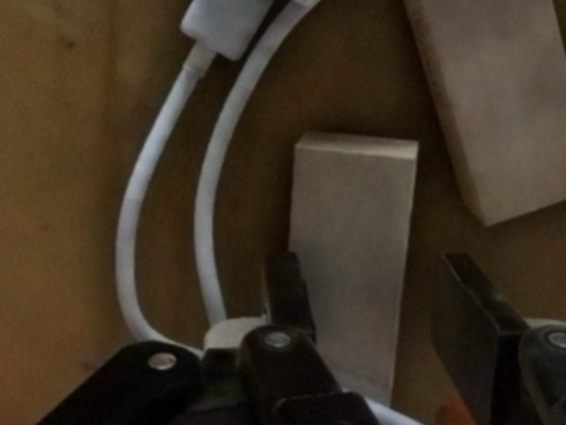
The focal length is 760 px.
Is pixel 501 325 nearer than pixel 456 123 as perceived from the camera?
Yes

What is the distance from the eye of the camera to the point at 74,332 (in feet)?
0.602

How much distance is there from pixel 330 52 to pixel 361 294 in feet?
0.172

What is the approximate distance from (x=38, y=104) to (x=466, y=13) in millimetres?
92

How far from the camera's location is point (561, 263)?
18.8cm

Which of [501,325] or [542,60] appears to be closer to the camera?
[501,325]

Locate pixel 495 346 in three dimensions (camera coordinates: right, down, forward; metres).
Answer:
(0.036, 0.023, 0.135)

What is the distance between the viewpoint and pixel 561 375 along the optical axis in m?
0.116

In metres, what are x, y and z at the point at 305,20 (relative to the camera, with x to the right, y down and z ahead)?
(0.005, -0.041, 0.163)

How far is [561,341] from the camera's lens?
0.125 m

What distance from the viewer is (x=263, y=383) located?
110 mm

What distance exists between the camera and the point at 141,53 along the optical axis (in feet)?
0.533

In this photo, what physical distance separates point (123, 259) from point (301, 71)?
0.056 meters

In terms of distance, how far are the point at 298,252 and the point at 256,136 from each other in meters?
0.028

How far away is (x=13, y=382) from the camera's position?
18.7 centimetres

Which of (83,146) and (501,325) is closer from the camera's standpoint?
(501,325)

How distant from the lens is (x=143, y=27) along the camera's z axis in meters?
0.161

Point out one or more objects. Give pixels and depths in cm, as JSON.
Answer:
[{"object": "wooden blocks", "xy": [508, 48], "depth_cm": 15.5}]
